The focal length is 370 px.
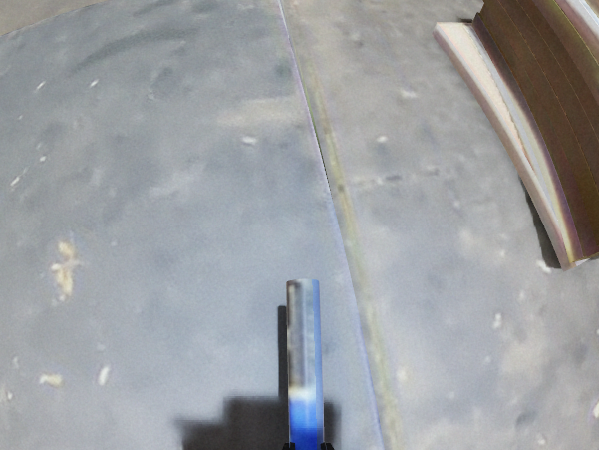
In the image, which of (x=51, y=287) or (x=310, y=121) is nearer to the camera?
(x=51, y=287)

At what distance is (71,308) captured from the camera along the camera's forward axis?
0.14 meters

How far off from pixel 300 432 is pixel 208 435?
0.215ft

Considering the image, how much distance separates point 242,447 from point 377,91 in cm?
18.6

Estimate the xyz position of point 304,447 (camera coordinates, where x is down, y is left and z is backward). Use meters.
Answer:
(0.051, -0.002, -0.076)

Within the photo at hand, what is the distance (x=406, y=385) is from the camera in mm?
144

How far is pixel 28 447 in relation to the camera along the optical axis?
0.11m

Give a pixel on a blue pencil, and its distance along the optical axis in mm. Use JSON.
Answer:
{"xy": [299, 348], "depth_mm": 84}

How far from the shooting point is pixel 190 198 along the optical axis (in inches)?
6.11

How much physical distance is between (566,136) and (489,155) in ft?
0.16

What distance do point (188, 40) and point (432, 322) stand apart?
0.20 metres

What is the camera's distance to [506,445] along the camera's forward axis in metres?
0.13

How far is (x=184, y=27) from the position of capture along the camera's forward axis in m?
0.19

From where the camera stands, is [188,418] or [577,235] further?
[577,235]

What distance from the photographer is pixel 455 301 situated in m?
0.16

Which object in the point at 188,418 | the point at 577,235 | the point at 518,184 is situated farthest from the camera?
the point at 518,184

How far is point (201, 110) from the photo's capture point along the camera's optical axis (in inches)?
6.74

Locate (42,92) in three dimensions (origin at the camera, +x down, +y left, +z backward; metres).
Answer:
(-0.077, 0.152, -0.174)
